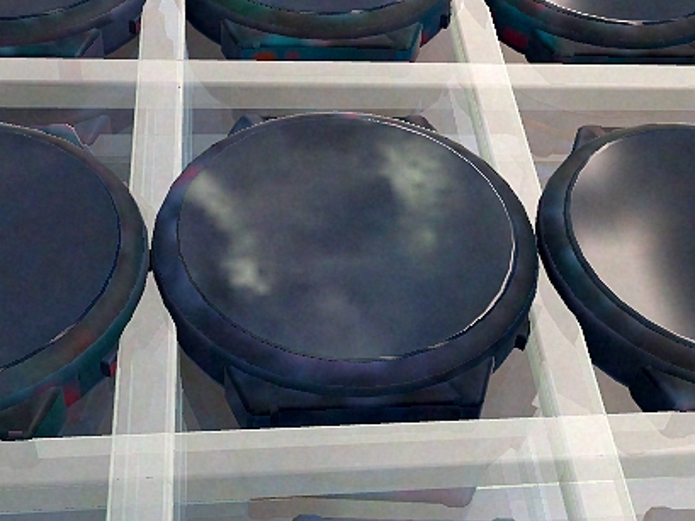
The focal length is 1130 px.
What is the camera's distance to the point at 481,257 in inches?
6.07

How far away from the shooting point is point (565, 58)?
0.637ft

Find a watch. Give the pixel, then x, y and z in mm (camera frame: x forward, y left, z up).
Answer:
[335,294], at (148, 2, -4)

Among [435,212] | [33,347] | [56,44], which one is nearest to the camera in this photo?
[33,347]

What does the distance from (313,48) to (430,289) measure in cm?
6.0

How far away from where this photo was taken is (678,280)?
0.153 meters

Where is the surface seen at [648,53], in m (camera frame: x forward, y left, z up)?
(0.196, -0.053, 0.037)

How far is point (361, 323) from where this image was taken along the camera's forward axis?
0.475 feet

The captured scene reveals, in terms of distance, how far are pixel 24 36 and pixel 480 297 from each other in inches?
3.45

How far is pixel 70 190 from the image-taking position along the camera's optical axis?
6.21 inches

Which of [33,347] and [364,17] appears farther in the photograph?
[364,17]

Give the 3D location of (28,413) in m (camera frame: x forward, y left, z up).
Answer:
(0.136, 0.038, -0.018)

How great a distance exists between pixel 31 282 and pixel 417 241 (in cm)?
5.1

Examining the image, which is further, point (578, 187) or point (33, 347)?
point (578, 187)

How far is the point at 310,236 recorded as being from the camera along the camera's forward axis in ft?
0.507

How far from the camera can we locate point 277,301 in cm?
14.6

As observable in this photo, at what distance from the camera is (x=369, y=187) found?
162 mm

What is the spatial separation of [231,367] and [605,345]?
0.050m
